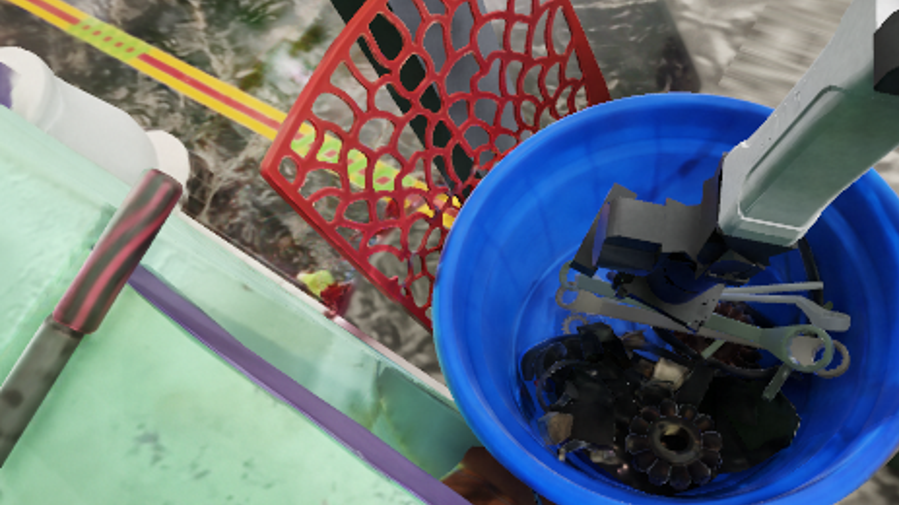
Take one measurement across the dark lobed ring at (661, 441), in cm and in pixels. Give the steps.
Physical size ≈ 9.3 cm
Opposite edges: (629, 435), (719, 453)
Size in pixels = √((719 - 629)² + (453 - 435)²) = 92 px
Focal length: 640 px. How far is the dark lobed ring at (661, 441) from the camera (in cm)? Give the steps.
Distance = focal length · physical size / size in pixels = 640 · 9.3 / 92 = 64.7 cm
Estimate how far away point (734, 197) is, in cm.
42.4
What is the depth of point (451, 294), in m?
0.673
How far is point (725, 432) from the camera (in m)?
0.750
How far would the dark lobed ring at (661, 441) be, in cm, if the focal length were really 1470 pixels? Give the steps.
Distance = focal length · physical size / size in pixels = 1470 · 9.3 / 92 = 148.6 cm
